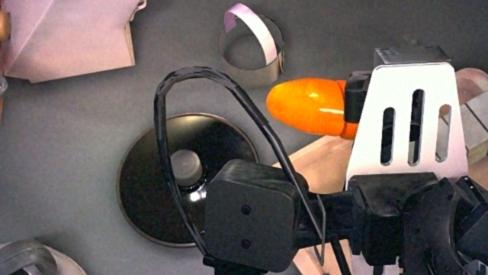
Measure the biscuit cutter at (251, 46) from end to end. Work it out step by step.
Physical size ≈ 5.8 cm
Endpoints: (218, 46), (283, 46)
Size in the image = 283 - 218 = 65 px
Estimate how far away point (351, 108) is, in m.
0.633
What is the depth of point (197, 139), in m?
0.940
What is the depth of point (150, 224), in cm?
91.4
